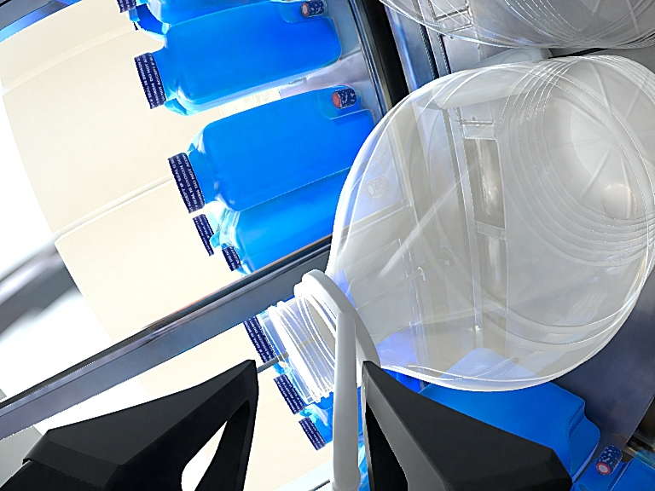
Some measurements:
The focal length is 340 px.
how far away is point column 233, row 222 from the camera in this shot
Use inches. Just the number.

26.2

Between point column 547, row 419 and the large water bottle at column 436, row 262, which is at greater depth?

point column 547, row 419

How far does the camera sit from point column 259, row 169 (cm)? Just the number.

59.9

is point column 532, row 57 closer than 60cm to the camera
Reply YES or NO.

YES.

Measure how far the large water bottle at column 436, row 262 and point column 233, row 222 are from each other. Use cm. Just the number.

59.8

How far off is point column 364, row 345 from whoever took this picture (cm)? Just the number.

12.3

